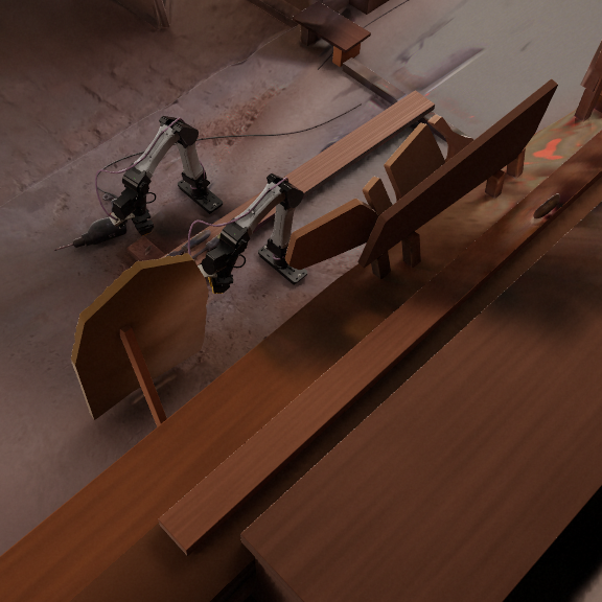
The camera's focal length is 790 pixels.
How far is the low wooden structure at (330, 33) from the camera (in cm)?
355.0
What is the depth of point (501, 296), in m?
2.233
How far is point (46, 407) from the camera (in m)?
2.573
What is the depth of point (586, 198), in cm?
253.1
